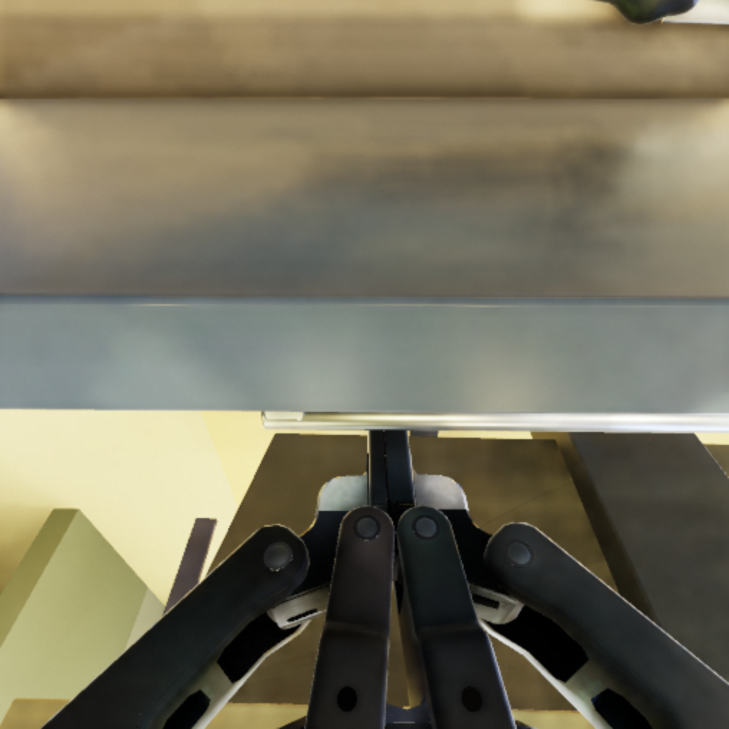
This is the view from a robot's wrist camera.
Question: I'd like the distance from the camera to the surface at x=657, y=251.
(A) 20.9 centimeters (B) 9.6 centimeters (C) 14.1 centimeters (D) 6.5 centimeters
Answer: D

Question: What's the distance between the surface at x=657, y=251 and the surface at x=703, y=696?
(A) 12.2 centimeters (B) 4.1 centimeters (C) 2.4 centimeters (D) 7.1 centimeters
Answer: D

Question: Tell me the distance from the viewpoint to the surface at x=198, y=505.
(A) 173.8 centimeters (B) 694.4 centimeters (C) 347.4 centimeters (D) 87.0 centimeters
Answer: A

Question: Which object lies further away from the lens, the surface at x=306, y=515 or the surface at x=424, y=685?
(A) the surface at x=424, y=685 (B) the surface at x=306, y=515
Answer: B

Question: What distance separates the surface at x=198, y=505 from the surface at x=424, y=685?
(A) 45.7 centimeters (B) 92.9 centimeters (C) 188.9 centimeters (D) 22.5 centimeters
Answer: C

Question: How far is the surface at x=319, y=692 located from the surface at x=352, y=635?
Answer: 0.9 centimeters

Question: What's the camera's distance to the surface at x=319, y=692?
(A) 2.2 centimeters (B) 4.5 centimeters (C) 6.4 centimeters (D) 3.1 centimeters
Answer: C

